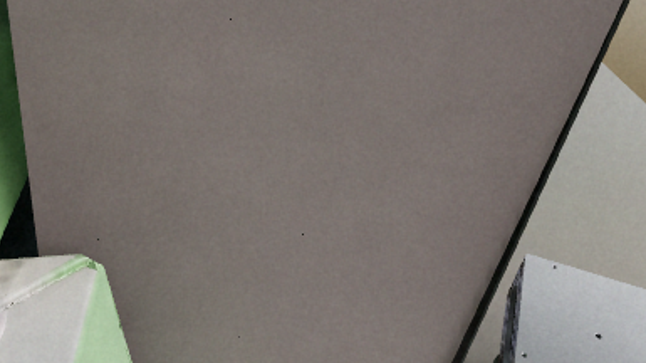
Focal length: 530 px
### What is the depth value of the surface at (542, 330) in centimeters? Round it. Leave out the unit.
98

### Could you check which is nearer to the camera, the surface at (309, 222) or the surface at (479, 41)?
surface at (479, 41)

### Less than 30 centimeters from the camera: is that where the surface at (39, 93) is?
Yes

### depth from camera for the surface at (495, 41)
[centimeters] Round it. Leave out the unit.
20

### Which is further into the scene, the surface at (104, 145) or the surface at (294, 336)?
surface at (294, 336)

